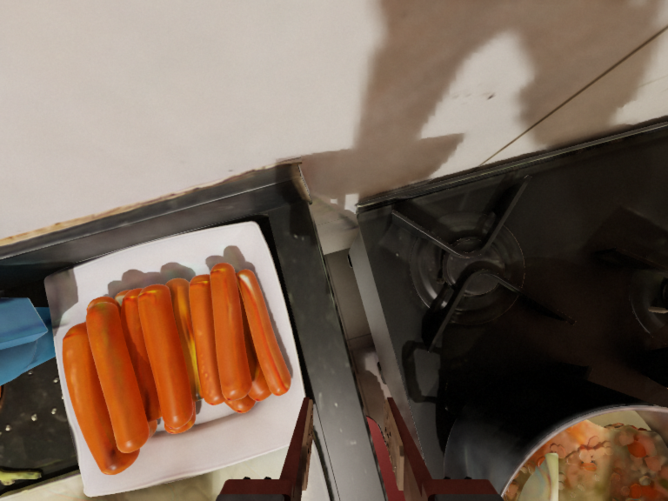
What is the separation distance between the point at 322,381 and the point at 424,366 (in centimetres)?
17.5

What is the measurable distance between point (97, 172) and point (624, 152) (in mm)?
600

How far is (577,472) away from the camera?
0.29 meters

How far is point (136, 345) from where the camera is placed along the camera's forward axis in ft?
0.79

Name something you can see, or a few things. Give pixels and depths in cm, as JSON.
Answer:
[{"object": "orange sausage", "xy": [125, 410], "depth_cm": 21.6}, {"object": "pan support", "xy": [438, 323], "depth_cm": 33.9}]

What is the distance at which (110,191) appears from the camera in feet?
0.59

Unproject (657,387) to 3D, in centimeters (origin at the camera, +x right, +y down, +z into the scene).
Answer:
(43.2, 18.3, 35.7)

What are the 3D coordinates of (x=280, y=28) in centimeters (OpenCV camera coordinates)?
(-2.0, -8.1, 9.8)

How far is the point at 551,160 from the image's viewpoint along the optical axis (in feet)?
1.25

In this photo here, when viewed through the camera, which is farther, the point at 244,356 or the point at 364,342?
the point at 364,342

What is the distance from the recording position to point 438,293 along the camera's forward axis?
1.205 feet

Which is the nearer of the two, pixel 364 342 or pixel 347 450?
pixel 347 450

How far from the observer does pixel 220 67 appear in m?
0.11

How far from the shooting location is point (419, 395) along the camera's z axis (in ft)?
1.19

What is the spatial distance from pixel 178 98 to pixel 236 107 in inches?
0.99

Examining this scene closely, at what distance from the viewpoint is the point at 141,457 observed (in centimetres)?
25.9

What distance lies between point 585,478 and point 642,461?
0.06m

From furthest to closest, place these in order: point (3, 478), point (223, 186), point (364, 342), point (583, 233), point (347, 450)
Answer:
point (364, 342), point (583, 233), point (3, 478), point (347, 450), point (223, 186)
